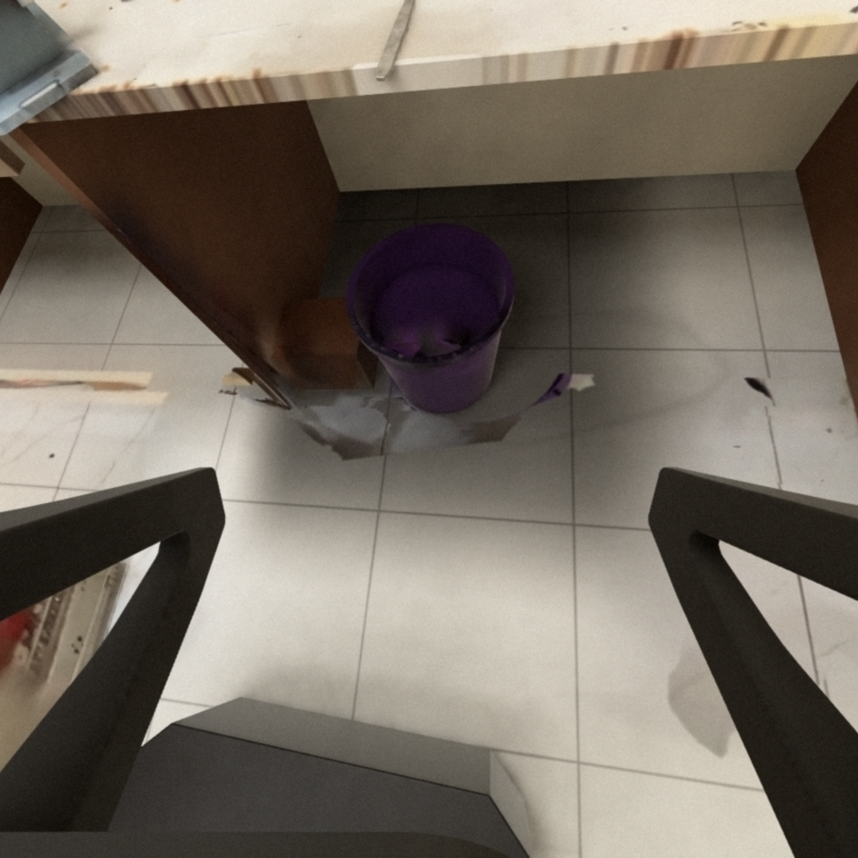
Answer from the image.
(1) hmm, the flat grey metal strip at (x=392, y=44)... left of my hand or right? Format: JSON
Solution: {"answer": "left"}
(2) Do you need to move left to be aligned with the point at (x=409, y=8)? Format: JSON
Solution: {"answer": true}
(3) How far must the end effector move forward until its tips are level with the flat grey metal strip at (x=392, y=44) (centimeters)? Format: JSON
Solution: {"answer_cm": 36.7}
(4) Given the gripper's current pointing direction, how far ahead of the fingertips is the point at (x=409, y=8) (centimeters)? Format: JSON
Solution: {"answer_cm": 39.6}
